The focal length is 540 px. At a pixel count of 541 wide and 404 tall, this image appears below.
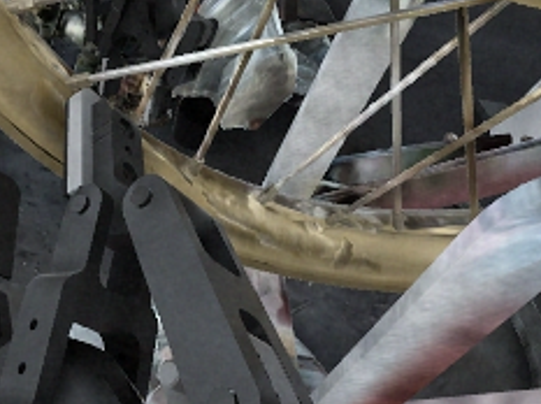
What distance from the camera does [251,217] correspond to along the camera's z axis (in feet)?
0.692

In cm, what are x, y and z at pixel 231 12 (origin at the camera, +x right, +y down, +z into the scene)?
(-4.1, -17.9, 51.5)

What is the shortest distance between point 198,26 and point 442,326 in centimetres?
31.9

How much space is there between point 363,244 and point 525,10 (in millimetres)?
949

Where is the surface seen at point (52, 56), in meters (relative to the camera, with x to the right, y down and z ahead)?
(-0.070, -0.047, 0.162)

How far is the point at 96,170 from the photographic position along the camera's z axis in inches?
5.26

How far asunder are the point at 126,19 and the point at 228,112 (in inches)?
4.94

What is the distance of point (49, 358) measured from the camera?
0.101 metres

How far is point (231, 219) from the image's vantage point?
20.7 cm

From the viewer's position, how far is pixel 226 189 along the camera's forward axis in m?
0.208

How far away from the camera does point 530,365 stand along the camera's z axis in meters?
0.422

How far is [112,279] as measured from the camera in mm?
135

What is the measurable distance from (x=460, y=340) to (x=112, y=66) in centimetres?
41.0

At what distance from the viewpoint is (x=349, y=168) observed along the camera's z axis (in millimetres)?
306

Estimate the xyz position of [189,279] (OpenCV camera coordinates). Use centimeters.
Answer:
(-1.6, 1.4, 9.9)

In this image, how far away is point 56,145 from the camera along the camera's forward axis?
16.4cm
